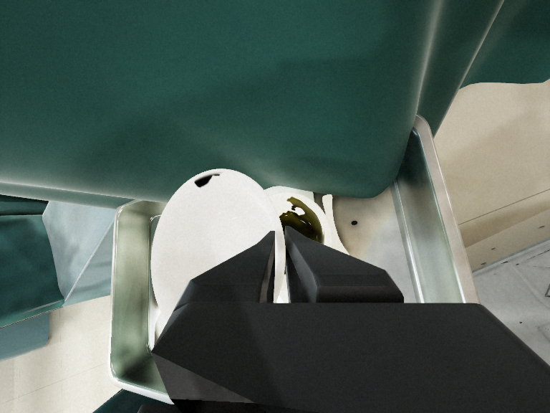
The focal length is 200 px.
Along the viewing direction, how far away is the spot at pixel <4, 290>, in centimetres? 52.6 cm
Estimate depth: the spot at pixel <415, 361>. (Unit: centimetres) 3.5 cm
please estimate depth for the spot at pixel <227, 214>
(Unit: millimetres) 176 mm
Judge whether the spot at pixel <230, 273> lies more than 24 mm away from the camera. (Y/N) Y
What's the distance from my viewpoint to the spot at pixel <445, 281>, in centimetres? 17.0 cm
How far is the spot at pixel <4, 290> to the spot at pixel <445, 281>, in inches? 37.3 in
